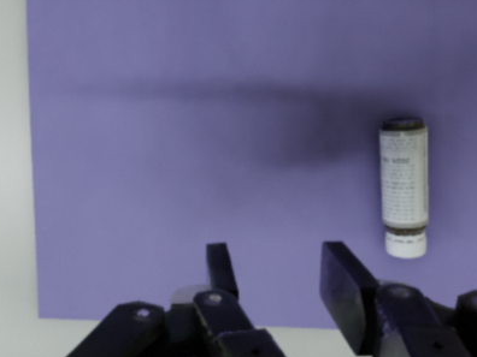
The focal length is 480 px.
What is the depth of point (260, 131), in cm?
27.5
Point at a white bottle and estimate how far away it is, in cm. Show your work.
Location: (408, 158)
Endpoints: (403, 118), (403, 235)
Apparent size = 235 - 118 = 117 px
Actual size ≈ 6.6 cm
Distance = focal length × actual size / apparent size = 480 × 6.6 / 117 = 27.1 cm
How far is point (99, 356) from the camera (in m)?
0.100
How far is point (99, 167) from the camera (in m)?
0.276
